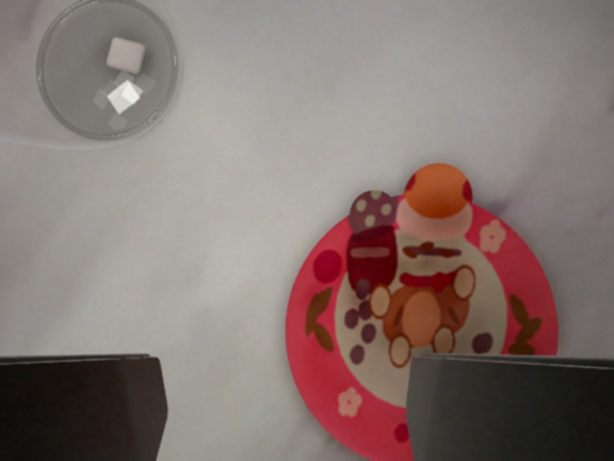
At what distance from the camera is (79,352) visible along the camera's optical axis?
260mm

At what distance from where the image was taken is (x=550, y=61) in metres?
0.241

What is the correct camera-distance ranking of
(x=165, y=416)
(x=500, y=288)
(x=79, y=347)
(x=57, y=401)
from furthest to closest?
(x=79, y=347) > (x=500, y=288) > (x=165, y=416) > (x=57, y=401)

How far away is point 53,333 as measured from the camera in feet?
0.858

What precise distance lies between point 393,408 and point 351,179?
0.317ft

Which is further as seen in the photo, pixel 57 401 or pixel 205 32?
pixel 205 32

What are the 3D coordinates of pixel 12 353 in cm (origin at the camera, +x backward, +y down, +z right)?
(-26.3, 5.5, -13.1)

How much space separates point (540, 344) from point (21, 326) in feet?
0.732

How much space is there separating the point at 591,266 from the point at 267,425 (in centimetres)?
15.0

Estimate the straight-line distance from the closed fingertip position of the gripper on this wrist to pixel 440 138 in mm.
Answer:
180

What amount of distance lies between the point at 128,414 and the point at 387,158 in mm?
193

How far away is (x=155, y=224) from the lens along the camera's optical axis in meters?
0.257

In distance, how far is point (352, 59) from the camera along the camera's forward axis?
249 millimetres

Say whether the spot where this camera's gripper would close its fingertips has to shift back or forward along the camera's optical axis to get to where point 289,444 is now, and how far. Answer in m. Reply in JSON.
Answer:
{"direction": "forward", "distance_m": 0.164}

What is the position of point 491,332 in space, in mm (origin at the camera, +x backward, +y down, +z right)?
(-240, 41, 75)

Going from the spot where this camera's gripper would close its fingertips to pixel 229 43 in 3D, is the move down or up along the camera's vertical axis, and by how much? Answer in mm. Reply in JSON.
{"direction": "up", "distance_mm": 103}

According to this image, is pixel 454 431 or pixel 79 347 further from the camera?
pixel 79 347

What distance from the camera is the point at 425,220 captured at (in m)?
0.243

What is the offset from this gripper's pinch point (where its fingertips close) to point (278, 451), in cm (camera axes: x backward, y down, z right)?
(-16.4, 7.2, -0.9)

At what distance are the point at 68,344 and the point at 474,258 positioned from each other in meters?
0.179

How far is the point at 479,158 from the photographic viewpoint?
0.800ft

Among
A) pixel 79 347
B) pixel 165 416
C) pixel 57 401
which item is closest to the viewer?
pixel 57 401

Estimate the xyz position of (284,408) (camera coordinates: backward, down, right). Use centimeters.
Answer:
(-25.1, 7.6, -1.0)

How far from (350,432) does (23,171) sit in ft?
0.599

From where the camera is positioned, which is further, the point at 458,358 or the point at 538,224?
the point at 538,224

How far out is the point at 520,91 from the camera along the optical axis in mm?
242

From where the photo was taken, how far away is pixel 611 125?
9.40 inches
